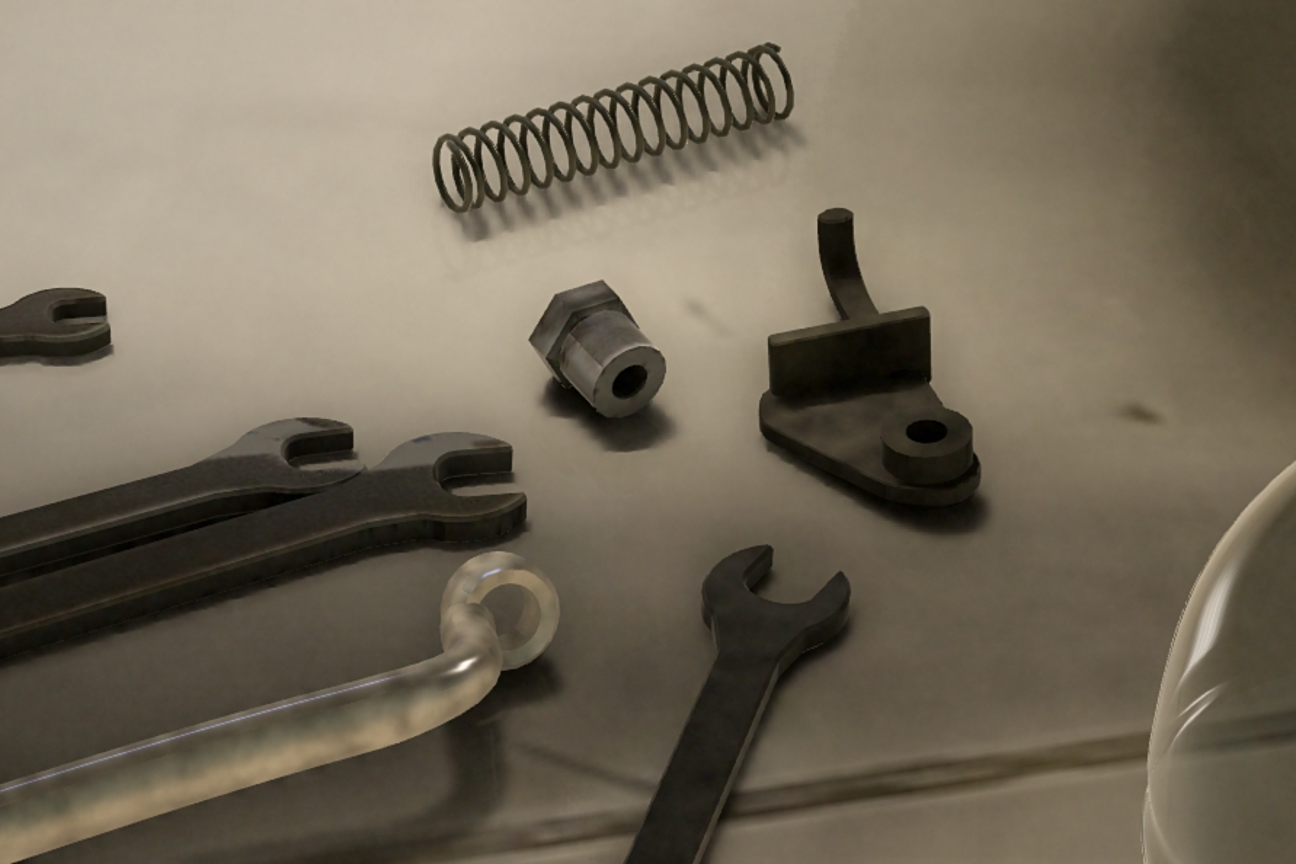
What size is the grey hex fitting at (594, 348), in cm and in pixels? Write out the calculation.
Physical size ~ 2.1 cm
Edge pixels: (554, 294), (640, 408)
Size in the image = sqrt((640 - 554)**2 + (408 - 294)**2) = 143 px
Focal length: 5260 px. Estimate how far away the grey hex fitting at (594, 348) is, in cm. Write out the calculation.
Distance = focal length * physical size / size in the image = 5260 * 2.1 / 143 = 77.2 cm
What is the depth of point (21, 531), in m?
0.721
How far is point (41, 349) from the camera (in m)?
0.763
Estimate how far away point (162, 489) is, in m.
0.730
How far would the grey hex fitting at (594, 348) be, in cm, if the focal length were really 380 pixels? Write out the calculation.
Distance = focal length * physical size / size in the image = 380 * 2.1 / 143 = 5.6 cm
